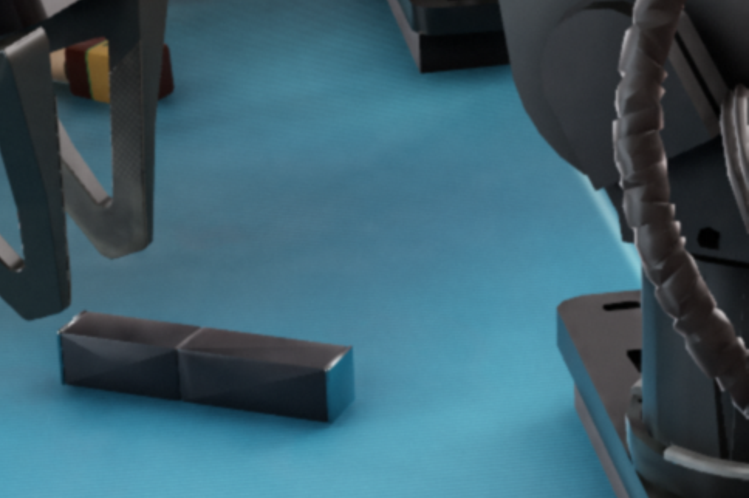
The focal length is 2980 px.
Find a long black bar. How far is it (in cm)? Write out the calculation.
Location: (287, 381)
Edge pixels: (190, 365), (354, 386)
Apparent span = sqrt((354 - 190)^2 + (386 - 365)^2) = 165 px
Real span ≈ 4.5 cm
Depth = focal length * real span / apparent span = 2980 * 4.5 / 165 = 81.3 cm
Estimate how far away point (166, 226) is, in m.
0.932
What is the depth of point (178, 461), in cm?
77.9
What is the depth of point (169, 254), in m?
0.911
